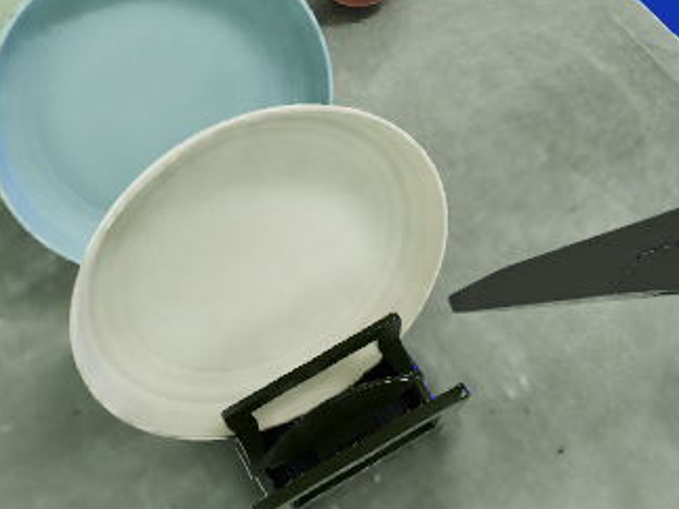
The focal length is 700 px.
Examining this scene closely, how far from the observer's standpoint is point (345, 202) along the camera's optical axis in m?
0.36

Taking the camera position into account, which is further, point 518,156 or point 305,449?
point 518,156

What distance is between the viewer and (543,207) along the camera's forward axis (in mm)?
471

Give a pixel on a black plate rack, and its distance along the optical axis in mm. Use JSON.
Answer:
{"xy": [362, 419], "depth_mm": 400}

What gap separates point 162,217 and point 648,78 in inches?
14.58

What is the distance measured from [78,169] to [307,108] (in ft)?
0.57

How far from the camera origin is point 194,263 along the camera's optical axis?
33.4 cm

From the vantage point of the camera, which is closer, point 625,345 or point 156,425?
point 156,425

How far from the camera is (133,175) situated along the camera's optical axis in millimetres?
413

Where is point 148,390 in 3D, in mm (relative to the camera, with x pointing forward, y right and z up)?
(359, -101, -71)

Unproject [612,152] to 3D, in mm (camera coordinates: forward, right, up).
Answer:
(486, 182, 68)

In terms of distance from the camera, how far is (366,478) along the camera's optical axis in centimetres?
40.2

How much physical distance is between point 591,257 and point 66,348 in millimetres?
387

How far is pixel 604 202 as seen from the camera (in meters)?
0.47

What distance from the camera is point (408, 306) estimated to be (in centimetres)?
40.3

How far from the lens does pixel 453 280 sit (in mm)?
451

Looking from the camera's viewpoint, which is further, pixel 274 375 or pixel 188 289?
pixel 274 375

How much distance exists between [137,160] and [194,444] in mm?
174
